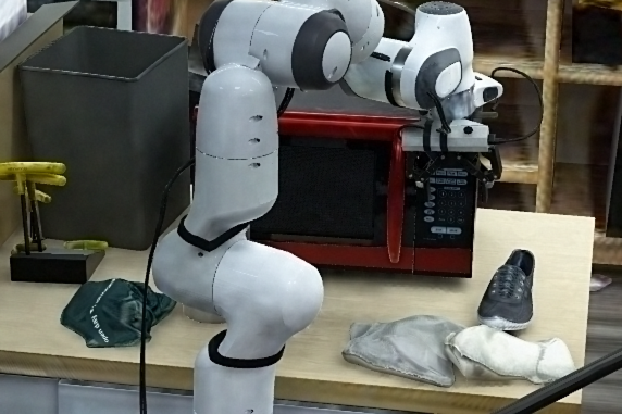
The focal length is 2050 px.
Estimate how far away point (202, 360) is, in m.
2.79
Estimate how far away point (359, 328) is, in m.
3.26
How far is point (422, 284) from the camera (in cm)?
347.4
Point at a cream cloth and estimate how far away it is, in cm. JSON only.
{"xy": [488, 356], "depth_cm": 309.0}
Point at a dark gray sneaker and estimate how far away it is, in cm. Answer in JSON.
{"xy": [515, 302], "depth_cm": 329.5}
